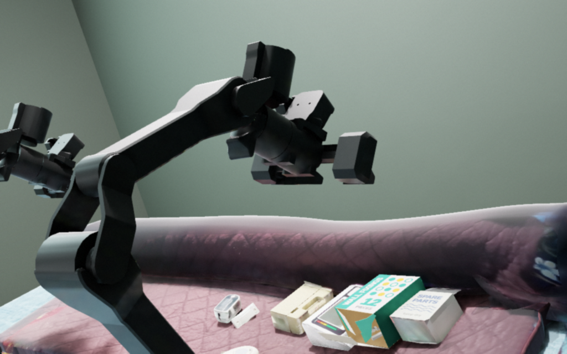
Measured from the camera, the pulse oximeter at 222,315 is 125cm away.
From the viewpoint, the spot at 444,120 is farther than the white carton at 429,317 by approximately 116cm.
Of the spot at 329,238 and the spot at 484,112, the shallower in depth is the spot at 329,238.
